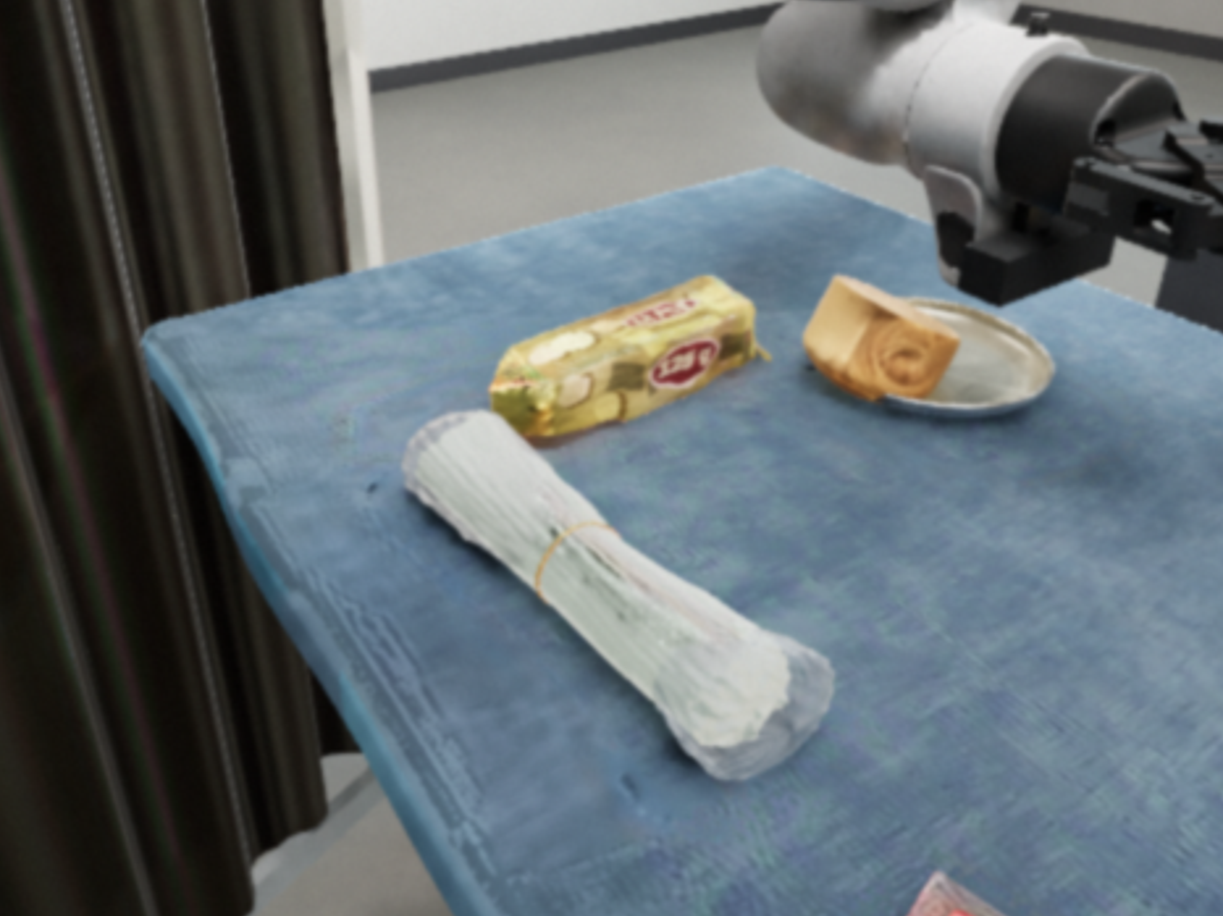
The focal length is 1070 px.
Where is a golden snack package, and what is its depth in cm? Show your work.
Location: (633, 379)
Endpoints: (606, 312), (642, 414)
Span in the image = sqrt((642 - 606)**2 + (414 - 312)**2) = 108 px
Actual span ~ 6.4 cm
Depth = focal length * actual span / span in the image = 1070 * 6.4 / 108 = 63.4 cm
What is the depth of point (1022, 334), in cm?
66.0
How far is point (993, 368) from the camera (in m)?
0.65
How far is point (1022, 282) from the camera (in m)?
0.53
